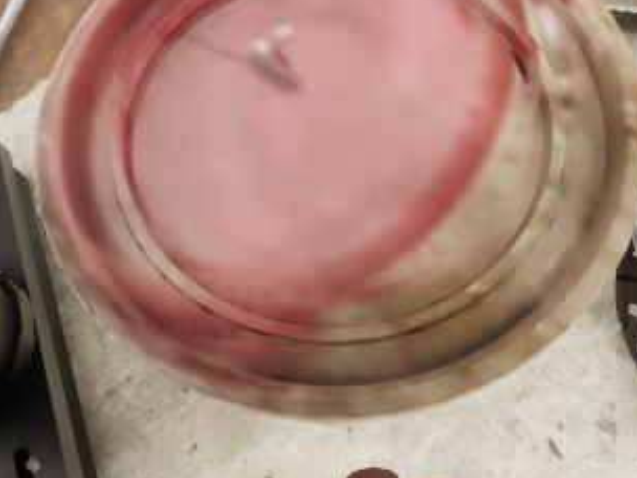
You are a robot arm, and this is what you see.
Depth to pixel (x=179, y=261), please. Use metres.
0.137
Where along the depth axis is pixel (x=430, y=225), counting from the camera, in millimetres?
136
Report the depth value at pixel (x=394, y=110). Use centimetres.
14.9
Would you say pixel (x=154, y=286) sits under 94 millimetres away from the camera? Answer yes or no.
No.
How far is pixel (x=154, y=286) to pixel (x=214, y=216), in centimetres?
2.3
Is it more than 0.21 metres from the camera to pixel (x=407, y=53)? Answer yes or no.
No.
